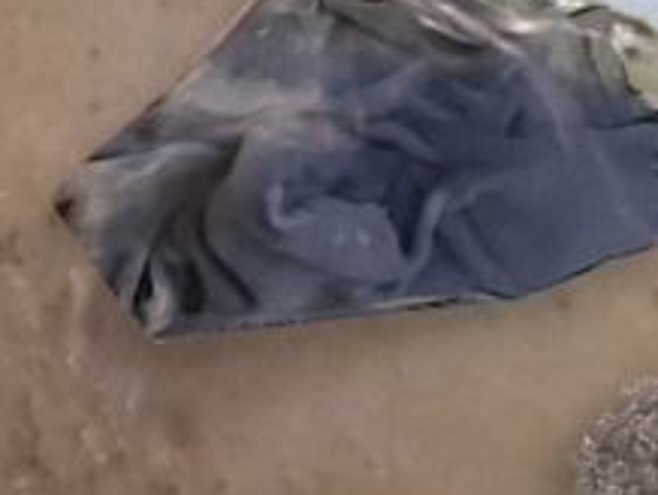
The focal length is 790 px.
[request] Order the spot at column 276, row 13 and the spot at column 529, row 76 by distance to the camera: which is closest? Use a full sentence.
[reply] In the depth comparison of the spot at column 276, row 13 and the spot at column 529, row 76, the closer one is the spot at column 529, row 76.
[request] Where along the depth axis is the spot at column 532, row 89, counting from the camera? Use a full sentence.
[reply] Measured from the camera, the spot at column 532, row 89 is 263 millimetres away.
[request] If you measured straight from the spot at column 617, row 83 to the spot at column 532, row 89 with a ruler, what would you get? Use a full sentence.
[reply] In the real scene, the spot at column 617, row 83 and the spot at column 532, row 89 are separated by 31 millimetres, point to point.
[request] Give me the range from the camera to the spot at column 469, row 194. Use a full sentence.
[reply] Along the camera's viewing axis, the spot at column 469, row 194 is 256 millimetres out.
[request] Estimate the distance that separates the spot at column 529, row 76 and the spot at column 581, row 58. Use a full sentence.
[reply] The estimated distance from the spot at column 581, row 58 to the spot at column 529, row 76 is 22 millimetres.
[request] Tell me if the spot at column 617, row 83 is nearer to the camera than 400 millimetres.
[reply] yep
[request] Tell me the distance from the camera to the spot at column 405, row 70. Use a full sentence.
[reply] In camera coordinates, the spot at column 405, row 70 has a depth of 274 millimetres.
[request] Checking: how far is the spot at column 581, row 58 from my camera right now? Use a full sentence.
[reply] Along the camera's viewing axis, the spot at column 581, row 58 is 273 millimetres out.
